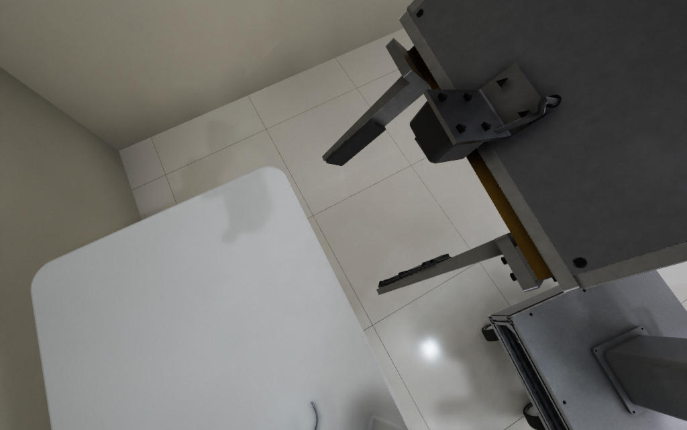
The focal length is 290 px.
How far off is pixel <341, 201> from whoever took this picture?
about 1.477 m

Estimate the camera's range to pixel <433, 140>.
about 0.123 m

Please report the distance between the lens and pixel <668, 175>.
about 0.098 m

Pick the nearer of pixel <661, 21> and pixel <347, 269>.
pixel <661, 21>

Under 0.8 m from the camera, pixel <205, 130>? Answer yes or no.
no

For this image, is pixel <498, 336> less than 2.4 m away from the camera? Answer yes or no.
yes

How far are pixel <347, 269> and pixel <661, 21> from each other?
about 1.311 m

What is the Euclidean distance between pixel <433, 140> and pixel <498, 336>?
about 1.153 m

